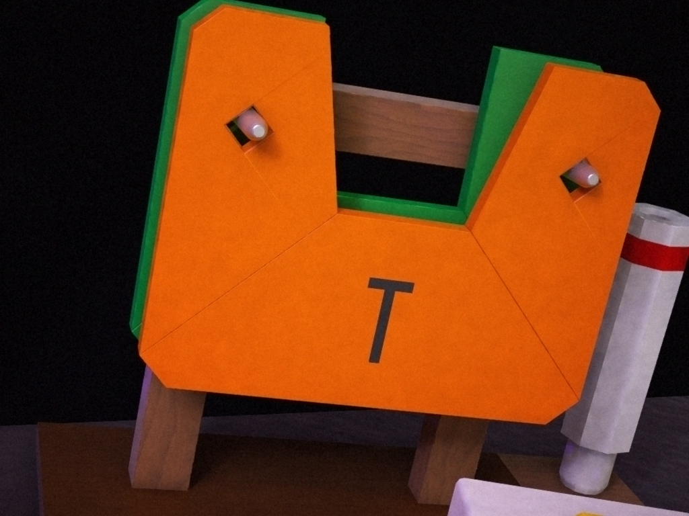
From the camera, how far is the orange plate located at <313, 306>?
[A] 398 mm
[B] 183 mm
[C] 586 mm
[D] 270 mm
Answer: [A]
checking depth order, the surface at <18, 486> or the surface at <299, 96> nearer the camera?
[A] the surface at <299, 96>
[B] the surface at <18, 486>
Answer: [A]
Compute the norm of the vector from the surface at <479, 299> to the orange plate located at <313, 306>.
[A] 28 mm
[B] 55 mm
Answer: [B]
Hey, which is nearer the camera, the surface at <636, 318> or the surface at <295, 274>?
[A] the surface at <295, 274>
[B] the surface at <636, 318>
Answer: [A]
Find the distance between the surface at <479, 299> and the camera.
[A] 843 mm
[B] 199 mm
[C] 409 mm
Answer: [C]
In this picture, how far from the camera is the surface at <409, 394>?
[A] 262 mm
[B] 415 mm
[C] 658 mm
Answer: [B]
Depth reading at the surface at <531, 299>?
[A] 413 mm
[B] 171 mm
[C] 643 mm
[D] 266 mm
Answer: [A]
